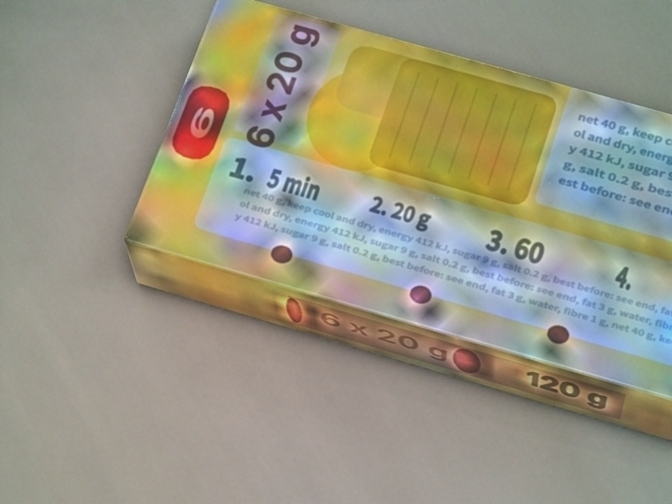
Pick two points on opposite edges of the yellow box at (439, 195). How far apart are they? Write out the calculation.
Real span ≈ 7.7 cm
Opposite edges: (392, 358), (479, 62)
Apparent span = sqrt((479 - 392)^2 + (358 - 62)^2) = 309 px
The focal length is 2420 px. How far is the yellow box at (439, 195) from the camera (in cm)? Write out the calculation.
Distance = focal length * real span / apparent span = 2420 * 7.7 / 309 = 60.3 cm
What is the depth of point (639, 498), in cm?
58.6
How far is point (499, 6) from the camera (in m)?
0.639
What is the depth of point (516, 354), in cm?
57.1
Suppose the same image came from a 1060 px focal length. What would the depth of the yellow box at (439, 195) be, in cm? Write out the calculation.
Distance = focal length * real span / apparent span = 1060 * 7.7 / 309 = 26.4 cm
